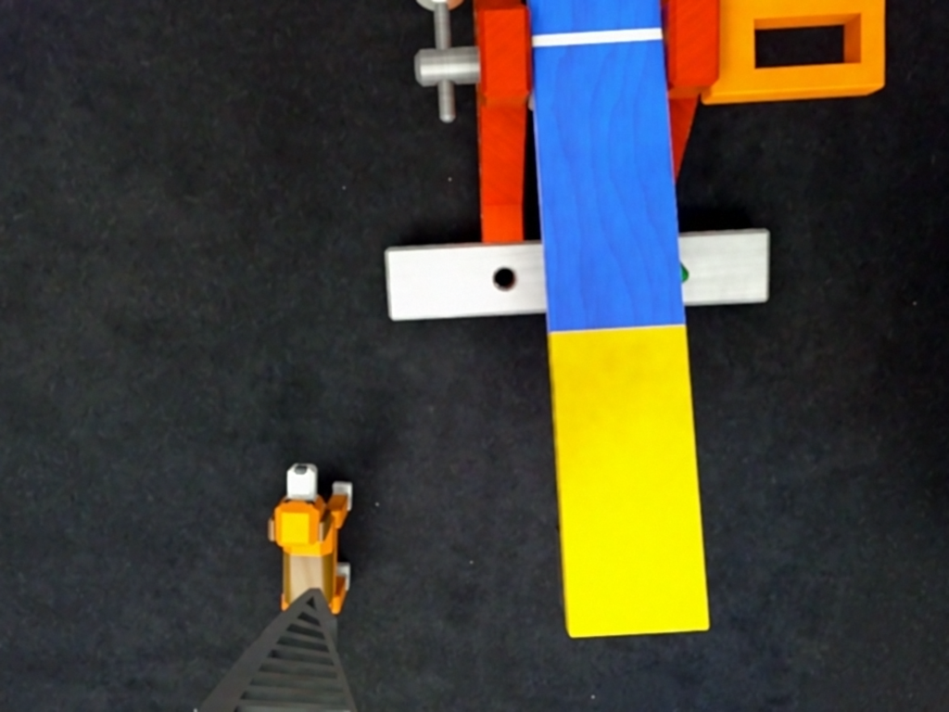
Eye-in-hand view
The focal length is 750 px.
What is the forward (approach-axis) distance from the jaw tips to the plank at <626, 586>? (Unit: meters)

0.013m

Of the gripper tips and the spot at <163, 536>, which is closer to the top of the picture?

the spot at <163, 536>

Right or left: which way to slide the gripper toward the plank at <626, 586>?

right

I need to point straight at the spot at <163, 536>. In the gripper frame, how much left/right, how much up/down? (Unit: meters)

left 0.086m / down 0.017m

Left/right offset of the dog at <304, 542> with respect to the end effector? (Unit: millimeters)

left 38mm

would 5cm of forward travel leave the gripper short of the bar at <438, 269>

yes

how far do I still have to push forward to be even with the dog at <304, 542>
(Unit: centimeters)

4.6cm

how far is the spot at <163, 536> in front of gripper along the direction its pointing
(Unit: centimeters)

8.1cm

